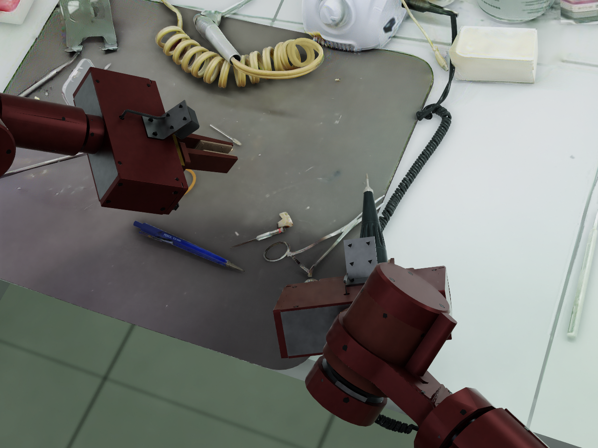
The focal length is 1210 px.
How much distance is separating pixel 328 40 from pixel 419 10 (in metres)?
0.106

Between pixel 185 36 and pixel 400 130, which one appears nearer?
pixel 400 130

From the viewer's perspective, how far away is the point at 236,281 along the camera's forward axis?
1231 mm

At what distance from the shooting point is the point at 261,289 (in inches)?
48.07

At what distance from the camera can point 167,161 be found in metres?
1.153

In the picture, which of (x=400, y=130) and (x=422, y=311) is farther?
(x=400, y=130)

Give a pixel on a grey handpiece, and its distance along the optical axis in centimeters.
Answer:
[214, 31], 136.4 centimeters

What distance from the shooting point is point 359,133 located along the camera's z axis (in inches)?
50.88

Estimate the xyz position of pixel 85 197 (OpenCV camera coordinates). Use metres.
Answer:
(-0.233, -0.029, 1.324)

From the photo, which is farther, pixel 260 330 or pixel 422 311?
pixel 260 330

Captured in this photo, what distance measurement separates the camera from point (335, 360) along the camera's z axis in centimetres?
82.4

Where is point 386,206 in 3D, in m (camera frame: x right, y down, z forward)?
(0.089, -0.018, 1.233)

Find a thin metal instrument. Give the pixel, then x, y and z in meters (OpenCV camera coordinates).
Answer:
[18, 170], at (-0.315, -0.060, 1.360)

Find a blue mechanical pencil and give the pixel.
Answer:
(172,238)

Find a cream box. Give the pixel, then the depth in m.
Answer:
(518, 59), 1.253 m

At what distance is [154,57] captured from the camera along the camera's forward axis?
1.405 m

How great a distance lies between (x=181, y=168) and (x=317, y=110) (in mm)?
220

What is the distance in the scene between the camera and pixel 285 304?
1004mm

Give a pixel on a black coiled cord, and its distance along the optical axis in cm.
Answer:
(396, 199), 123.4 cm

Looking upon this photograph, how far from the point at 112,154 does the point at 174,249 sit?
177mm

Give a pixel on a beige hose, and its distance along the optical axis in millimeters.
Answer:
(277, 75), 1285 millimeters

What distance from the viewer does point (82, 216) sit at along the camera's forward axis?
1.312 metres

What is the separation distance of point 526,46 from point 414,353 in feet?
1.780
